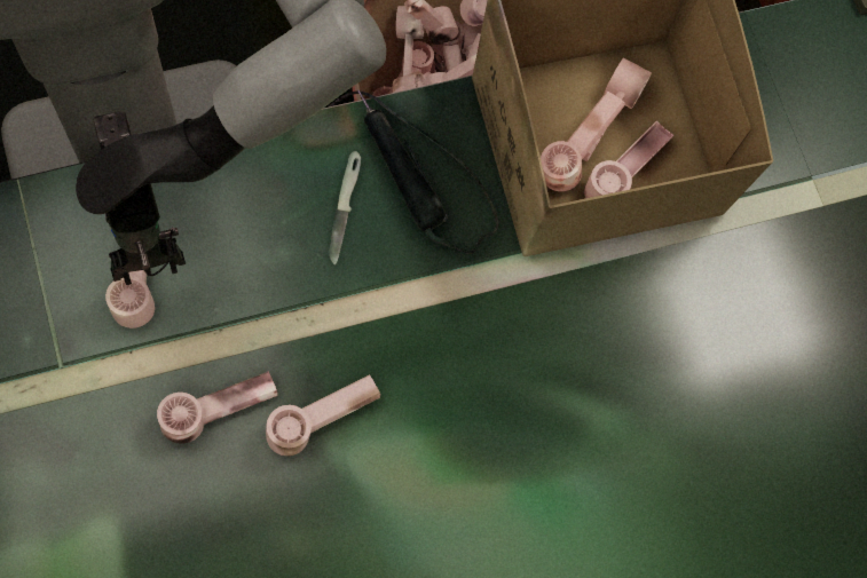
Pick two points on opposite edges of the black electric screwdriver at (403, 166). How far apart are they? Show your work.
Actual size ≈ 21.1 cm
Opposite edges: (370, 107), (436, 226)
Size in pixels = √((436 − 370)² + (226 − 107)²) = 136 px
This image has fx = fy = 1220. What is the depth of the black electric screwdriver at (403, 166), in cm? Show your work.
Distance from the camera = focal length × actual size / size in pixels = 1220 × 21.1 / 136 = 189.3 cm
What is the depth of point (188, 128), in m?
1.376
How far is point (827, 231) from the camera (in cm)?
187.1
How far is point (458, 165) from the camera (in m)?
1.849
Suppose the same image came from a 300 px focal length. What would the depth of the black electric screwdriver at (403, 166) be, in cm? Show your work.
Distance from the camera = focal length × actual size / size in pixels = 300 × 21.1 / 136 = 46.5 cm
